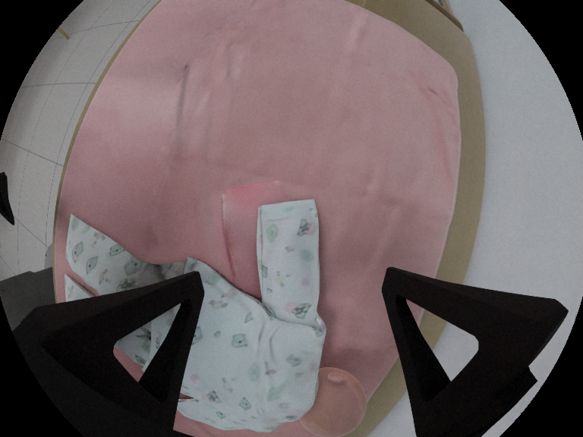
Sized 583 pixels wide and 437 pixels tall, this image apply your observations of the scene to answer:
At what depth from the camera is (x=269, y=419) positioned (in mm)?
176

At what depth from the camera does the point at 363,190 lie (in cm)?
26.7

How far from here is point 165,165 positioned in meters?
0.221

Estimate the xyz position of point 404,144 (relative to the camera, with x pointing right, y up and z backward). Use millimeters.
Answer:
(175, 115, -276)

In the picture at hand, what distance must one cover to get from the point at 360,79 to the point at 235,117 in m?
0.199

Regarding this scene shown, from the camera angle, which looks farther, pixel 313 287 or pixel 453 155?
pixel 453 155

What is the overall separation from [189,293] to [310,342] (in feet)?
0.578

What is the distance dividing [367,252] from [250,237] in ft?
0.522

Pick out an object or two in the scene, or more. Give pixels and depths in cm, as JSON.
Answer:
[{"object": "white patterned baby clothes", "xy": [257, 371], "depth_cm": 17.7}]

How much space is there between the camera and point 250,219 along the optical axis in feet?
0.801

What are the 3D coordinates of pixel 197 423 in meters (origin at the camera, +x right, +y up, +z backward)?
(-0.193, -0.422, -0.244)

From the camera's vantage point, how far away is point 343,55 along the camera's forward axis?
0.824ft

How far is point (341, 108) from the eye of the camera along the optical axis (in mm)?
255

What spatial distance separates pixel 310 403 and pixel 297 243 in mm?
200

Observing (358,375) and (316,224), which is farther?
(358,375)

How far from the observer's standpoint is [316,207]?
257mm

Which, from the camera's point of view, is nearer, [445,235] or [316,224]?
[316,224]

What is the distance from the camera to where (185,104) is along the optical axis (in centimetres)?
22.0
